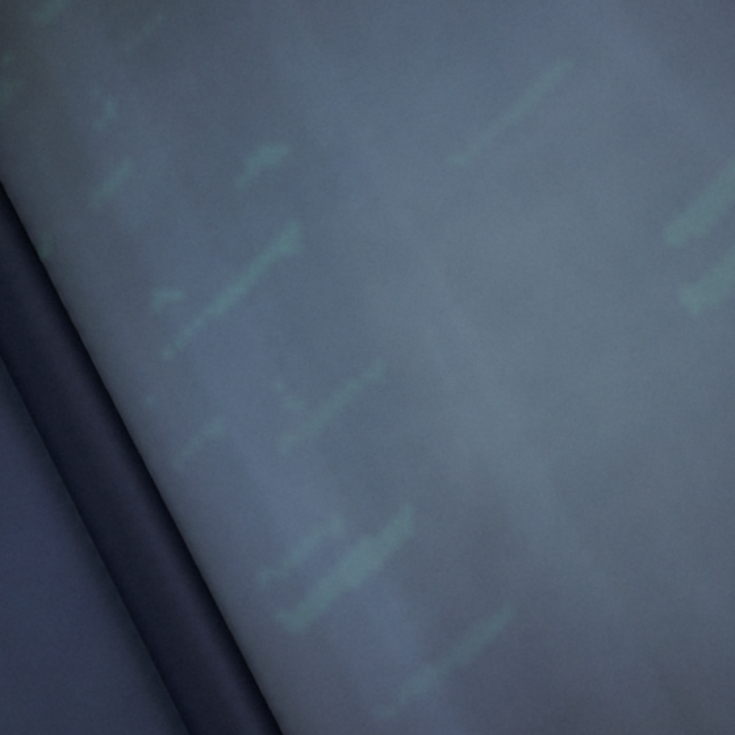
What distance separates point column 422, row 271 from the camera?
50.1cm.
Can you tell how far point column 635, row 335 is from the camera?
46.7cm.
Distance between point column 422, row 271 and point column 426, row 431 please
3.3cm.
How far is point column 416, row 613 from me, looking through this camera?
51.8cm.
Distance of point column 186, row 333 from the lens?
55.3cm.
